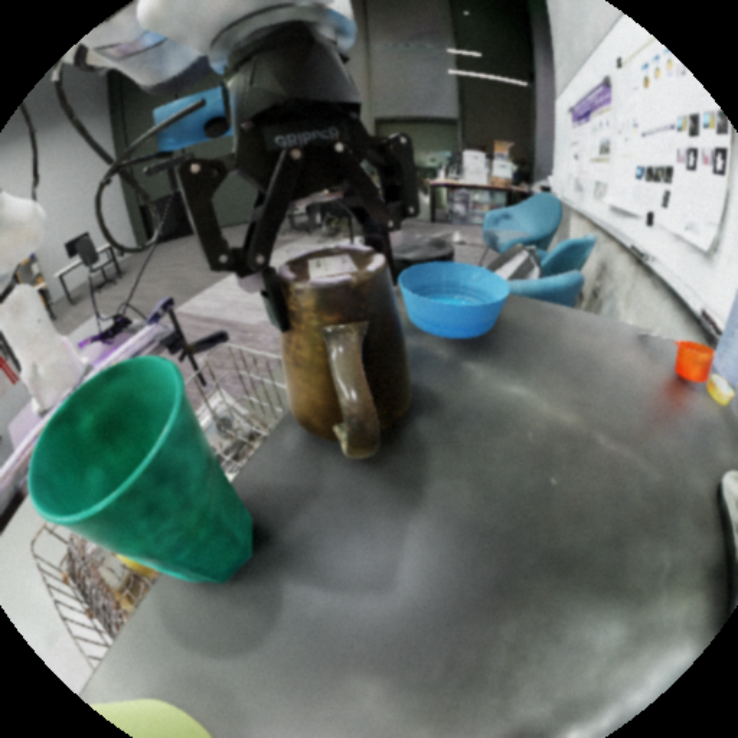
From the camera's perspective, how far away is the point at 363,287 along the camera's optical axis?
150mm

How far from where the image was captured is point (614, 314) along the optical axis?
3.572 feet

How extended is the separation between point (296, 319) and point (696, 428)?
376mm

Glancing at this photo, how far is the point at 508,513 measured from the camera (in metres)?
0.156

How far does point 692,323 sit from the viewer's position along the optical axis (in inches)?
19.27

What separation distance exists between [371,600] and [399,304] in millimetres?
318

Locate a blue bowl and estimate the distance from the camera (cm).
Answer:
(436,296), 36.7 cm

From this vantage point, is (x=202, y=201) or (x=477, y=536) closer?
(x=202, y=201)

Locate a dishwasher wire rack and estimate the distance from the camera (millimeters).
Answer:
(95, 574), 196 millimeters

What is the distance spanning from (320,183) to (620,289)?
152.1 centimetres

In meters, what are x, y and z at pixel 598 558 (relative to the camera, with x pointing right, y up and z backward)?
(0.138, -0.114, -0.119)

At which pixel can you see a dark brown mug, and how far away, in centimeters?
[343, 314], 15.2 centimeters

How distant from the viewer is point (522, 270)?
85.6 centimetres

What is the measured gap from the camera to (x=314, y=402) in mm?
184

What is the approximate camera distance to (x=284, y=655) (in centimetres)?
9.9

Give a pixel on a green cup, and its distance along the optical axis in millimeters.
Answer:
(131, 477), 65 millimeters

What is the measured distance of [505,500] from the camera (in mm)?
163

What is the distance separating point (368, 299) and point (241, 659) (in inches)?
8.14

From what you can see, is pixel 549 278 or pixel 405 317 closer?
pixel 405 317

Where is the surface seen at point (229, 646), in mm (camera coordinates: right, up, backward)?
(-74, -147, -99)

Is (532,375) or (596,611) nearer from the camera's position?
(596,611)
